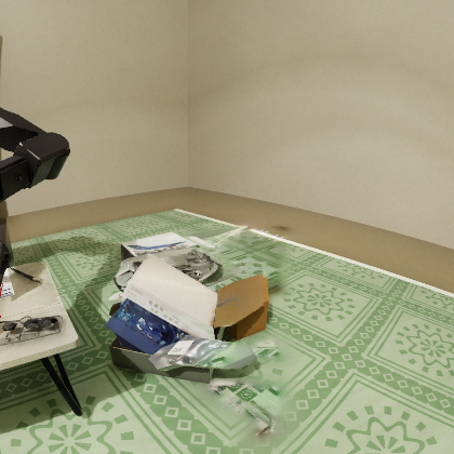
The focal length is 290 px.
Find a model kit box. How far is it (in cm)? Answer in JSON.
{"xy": [185, 305], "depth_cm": 64.9}
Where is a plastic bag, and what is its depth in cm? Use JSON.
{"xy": [216, 351], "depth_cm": 56.7}
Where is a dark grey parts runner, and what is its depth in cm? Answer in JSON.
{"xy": [28, 323], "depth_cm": 38.1}
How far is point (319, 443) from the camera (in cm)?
42.2
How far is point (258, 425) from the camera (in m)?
0.480
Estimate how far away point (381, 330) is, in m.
0.736
